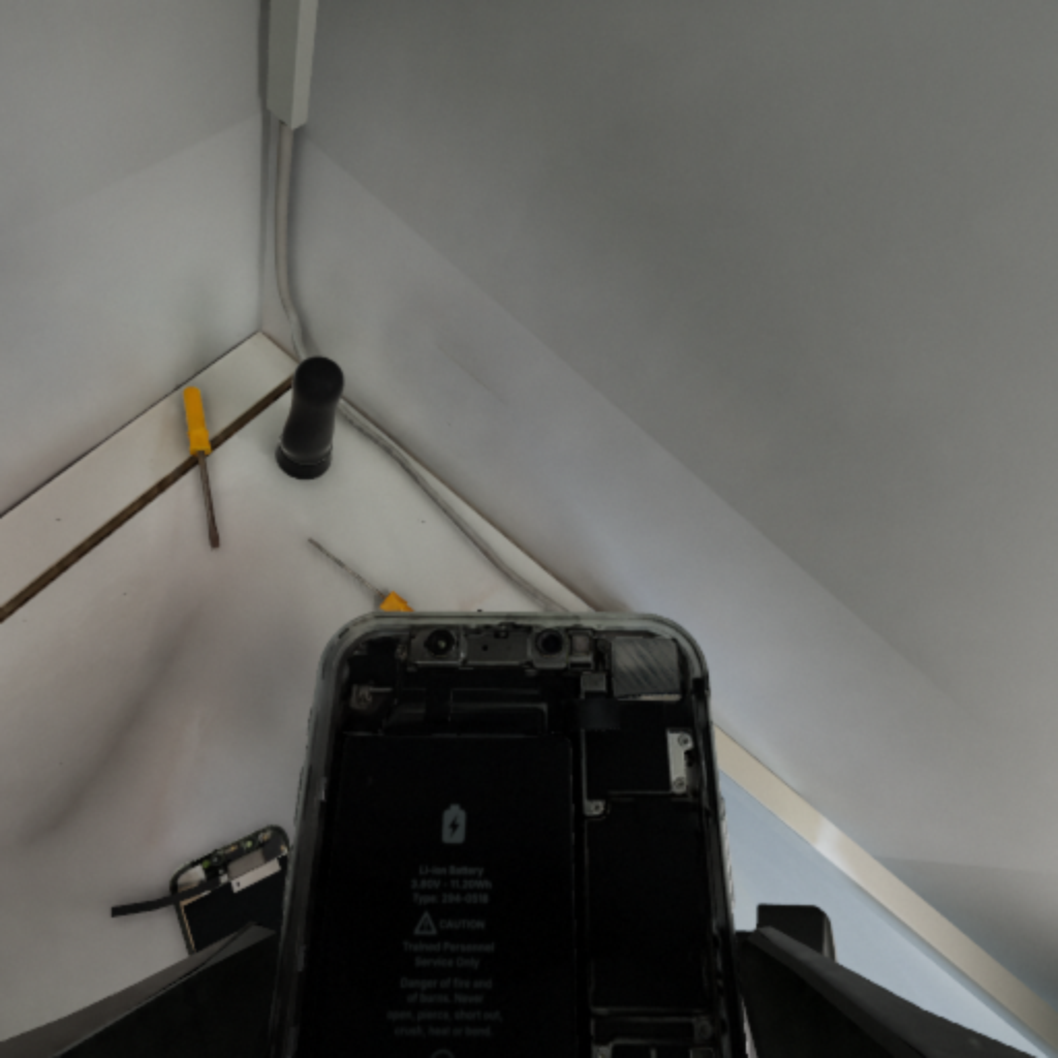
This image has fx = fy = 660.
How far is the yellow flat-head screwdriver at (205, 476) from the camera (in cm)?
53.8
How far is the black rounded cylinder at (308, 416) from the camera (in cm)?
44.5
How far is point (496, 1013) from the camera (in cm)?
10.5
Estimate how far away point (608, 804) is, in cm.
11.9
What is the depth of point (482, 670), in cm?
13.0
